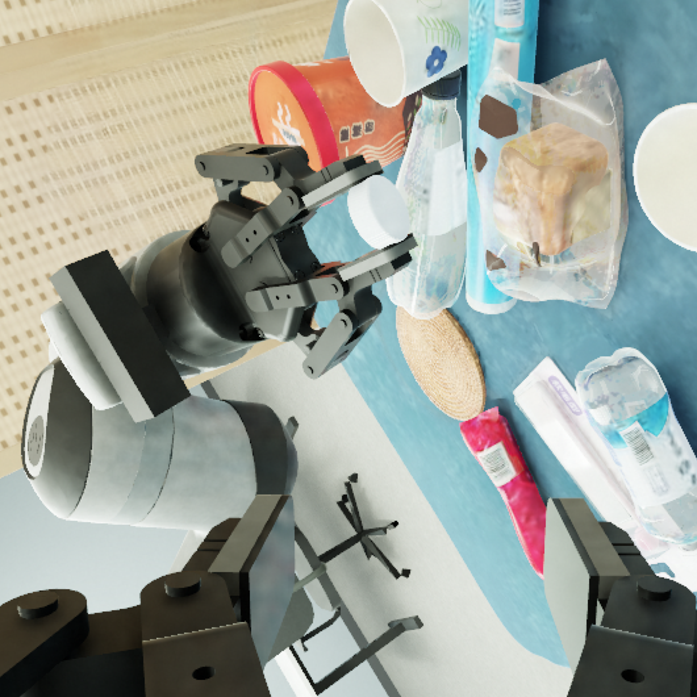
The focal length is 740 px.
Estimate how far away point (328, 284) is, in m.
0.365
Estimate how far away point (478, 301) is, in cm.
62.8
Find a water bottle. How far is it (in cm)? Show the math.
Pixel: (650, 446)
Opposite edges: (617, 469), (684, 435)
Apparent size = √((684 − 617)² + (469 − 435)²) = 75 px
Actual size ≈ 5.5 cm
Depth = focal length × actual size / apparent size = 740 × 5.5 / 75 = 54.3 cm
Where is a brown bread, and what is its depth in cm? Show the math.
Pixel: (556, 168)
Opposite edges: (476, 189), (624, 181)
Apparent size = √((624 − 476)² + (189 − 181)²) = 148 px
Actual size ≈ 10.0 cm
Depth = focal length × actual size / apparent size = 740 × 10.0 / 148 = 50.0 cm
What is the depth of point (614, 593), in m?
0.109
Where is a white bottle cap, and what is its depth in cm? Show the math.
Pixel: (378, 211)
Opposite edges: (363, 181), (394, 243)
Apparent size = √((394 − 363)² + (243 − 181)²) = 69 px
Actual size ≈ 3.0 cm
Depth = focal length × actual size / apparent size = 740 × 3.0 / 69 = 32.2 cm
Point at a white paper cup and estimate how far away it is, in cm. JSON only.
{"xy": [412, 48], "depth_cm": 49.2}
